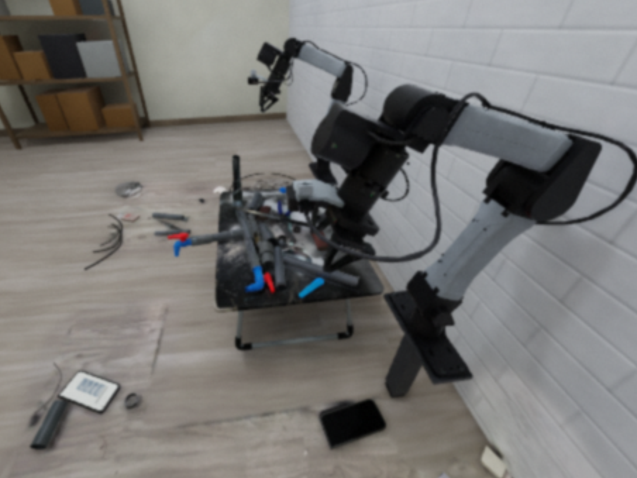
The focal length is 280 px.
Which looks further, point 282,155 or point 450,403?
point 282,155

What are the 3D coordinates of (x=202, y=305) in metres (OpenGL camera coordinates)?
(-0.444, -0.234, -1.002)

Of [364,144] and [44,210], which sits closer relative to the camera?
[364,144]

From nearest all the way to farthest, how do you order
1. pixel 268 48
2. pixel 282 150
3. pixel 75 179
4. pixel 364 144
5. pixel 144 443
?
pixel 364 144 → pixel 144 443 → pixel 268 48 → pixel 75 179 → pixel 282 150

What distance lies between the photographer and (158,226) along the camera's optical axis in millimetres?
1298

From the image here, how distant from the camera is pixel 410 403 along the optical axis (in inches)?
34.81

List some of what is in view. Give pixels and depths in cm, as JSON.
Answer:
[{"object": "white square card", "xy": [90, 385], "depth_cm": 74.4}, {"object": "long gray pipe", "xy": [302, 264], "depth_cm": 82.3}, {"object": "black phone", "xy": [340, 427], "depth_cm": 79.9}]

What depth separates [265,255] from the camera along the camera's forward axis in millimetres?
811

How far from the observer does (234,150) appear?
6.937ft

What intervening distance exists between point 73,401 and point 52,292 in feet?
1.59

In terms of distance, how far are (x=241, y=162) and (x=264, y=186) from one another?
0.49 meters

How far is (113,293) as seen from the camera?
0.97m

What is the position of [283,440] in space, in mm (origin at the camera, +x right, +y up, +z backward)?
(-104, -485, -762)

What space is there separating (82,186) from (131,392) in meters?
1.45

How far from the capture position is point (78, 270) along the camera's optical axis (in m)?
1.03

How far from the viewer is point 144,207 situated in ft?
4.59

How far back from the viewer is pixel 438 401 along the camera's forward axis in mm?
904

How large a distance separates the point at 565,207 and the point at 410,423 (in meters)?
0.64
